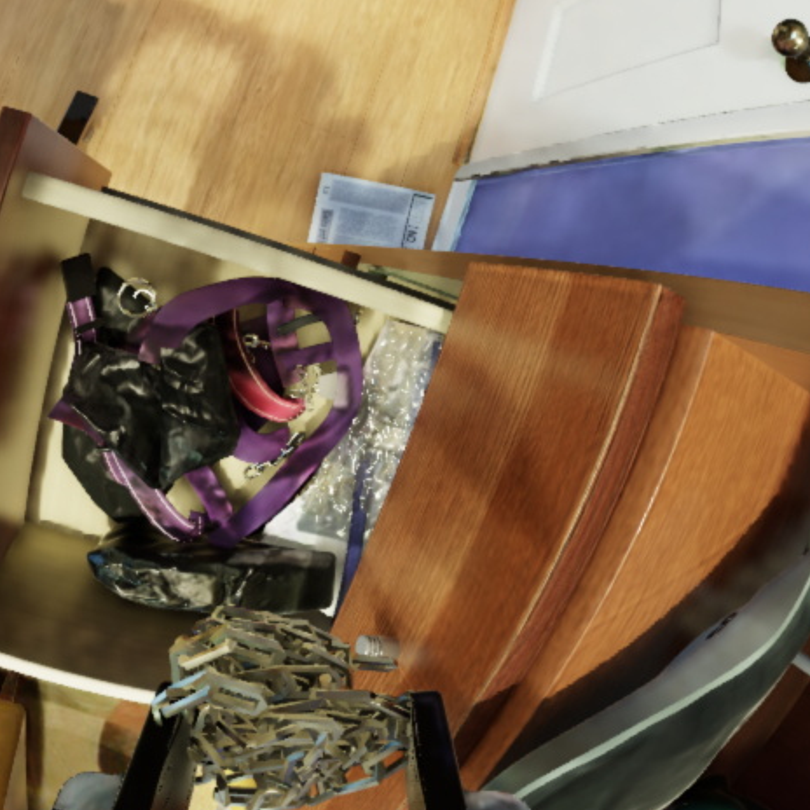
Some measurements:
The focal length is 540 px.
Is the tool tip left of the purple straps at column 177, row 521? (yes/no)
No
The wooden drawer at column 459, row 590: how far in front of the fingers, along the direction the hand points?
~8.1 centimeters
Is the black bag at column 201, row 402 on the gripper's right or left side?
Left
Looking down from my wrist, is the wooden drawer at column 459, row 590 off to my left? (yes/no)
No
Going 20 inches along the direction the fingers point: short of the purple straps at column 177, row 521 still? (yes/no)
No
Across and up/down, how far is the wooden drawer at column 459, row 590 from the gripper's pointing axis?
Right by 5.5 centimeters and down by 2.8 centimeters
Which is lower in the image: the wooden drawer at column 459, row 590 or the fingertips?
The fingertips
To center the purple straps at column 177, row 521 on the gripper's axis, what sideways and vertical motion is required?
Left by 11.2 centimeters and down by 10.9 centimeters
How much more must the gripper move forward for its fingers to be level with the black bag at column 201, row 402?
~25.9 centimeters
